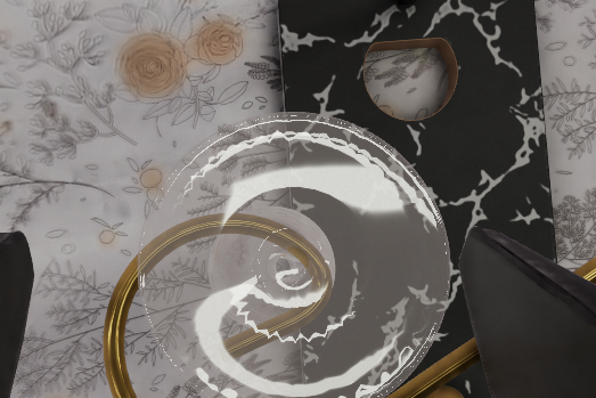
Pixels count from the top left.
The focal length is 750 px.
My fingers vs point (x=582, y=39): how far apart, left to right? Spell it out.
Right by twenty centimetres
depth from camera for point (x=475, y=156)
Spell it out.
Forty-one centimetres
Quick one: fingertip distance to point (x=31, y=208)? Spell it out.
Thirty-two centimetres
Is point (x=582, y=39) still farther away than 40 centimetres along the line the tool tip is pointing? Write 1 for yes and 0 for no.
0
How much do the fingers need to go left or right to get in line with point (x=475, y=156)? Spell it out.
Right by thirteen centimetres
